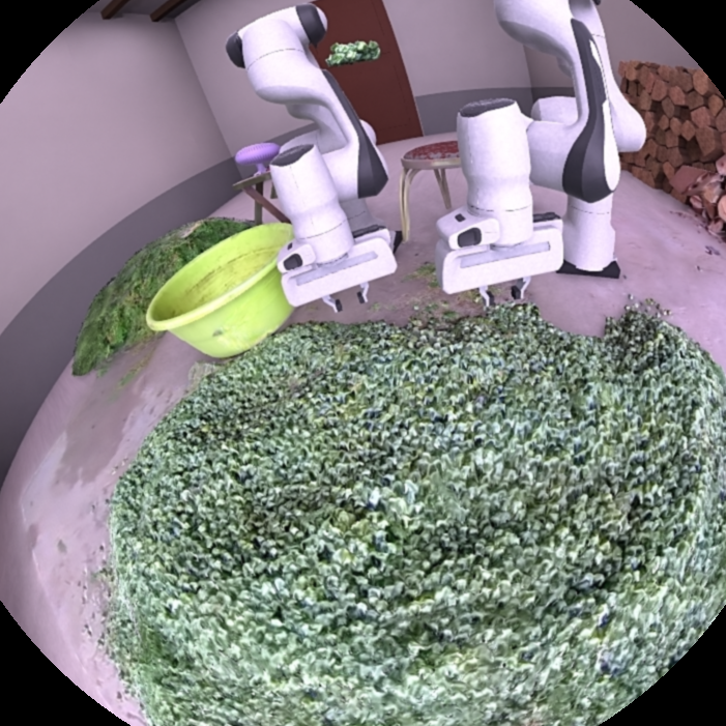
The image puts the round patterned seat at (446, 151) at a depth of 0.571 metres.
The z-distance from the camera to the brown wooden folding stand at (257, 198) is 1.002 metres.
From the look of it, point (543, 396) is 0.377 metres from the camera.
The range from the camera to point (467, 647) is 0.186 metres.
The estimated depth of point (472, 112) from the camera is 0.233 metres.
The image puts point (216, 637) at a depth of 0.223 metres.
